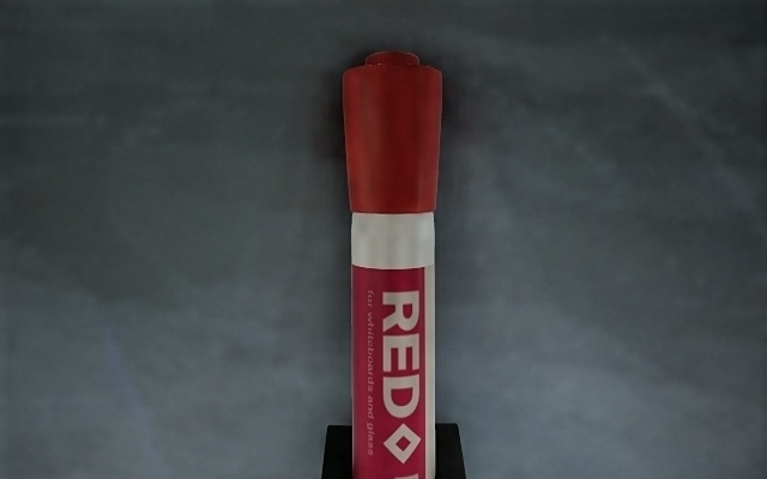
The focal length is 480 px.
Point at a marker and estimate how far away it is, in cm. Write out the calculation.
Position in the image: (386, 247)
Opposite edges: (352, 345), (435, 345)
Size in the image = 435 - 352 = 83 px
True size ≈ 1.6 cm
Depth = focal length * true size / size in the image = 480 * 1.6 / 83 = 9.3 cm
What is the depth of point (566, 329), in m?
0.11
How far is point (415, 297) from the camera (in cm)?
8.7
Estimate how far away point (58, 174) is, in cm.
9.7
